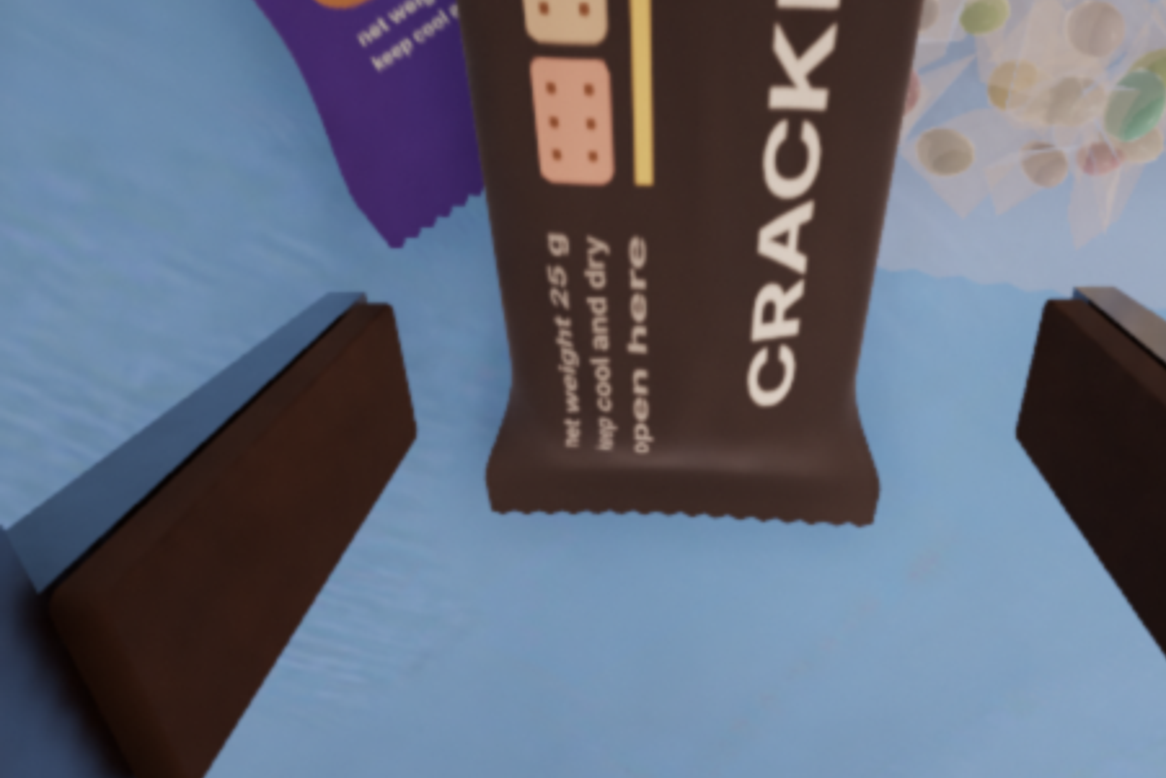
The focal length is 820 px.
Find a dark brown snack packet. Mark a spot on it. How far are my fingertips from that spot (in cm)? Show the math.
Where the fingertips would meet: pixel (712, 369), depth ≈ 8.4 cm
Dark brown snack packet: pixel (632, 148), depth ≈ 7.6 cm
Forward = object depth − fingertip depth = 7.6 − 8.4 = -0.8 cm
Right of the fingertips ≈ -0.8 cm
Down from the fingertips ≈ -1.9 cm
Total distance = √(forward² + right² + down²) = √((-0.8)² + (-0.8)² + (-1.9)²) = 2.2 cm
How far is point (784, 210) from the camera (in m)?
0.080
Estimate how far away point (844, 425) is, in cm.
10.1
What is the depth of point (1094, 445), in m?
0.068
